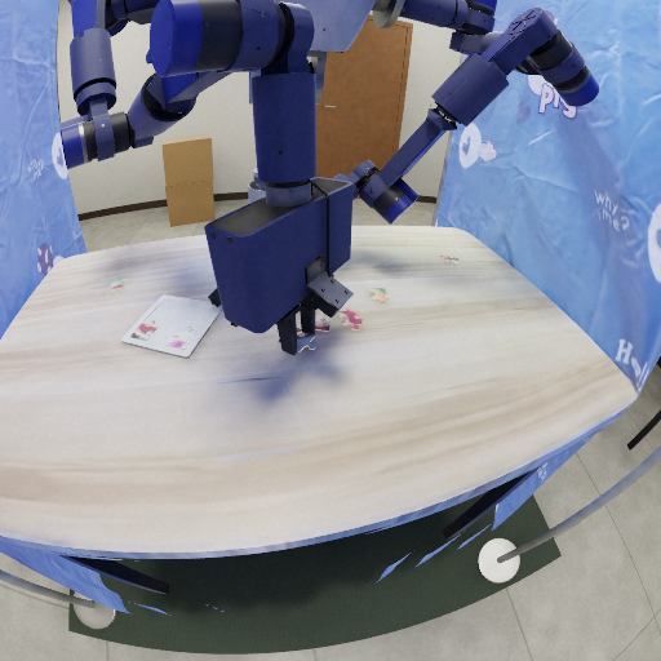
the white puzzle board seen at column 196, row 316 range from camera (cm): 41
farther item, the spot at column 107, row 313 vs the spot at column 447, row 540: spot at column 447, row 540
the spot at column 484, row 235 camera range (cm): 71
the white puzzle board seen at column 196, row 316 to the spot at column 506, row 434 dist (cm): 41
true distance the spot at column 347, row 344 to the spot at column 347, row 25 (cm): 57
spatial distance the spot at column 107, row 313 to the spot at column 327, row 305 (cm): 36
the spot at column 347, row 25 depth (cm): 40
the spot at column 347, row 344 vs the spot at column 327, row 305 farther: spot at column 347, row 344
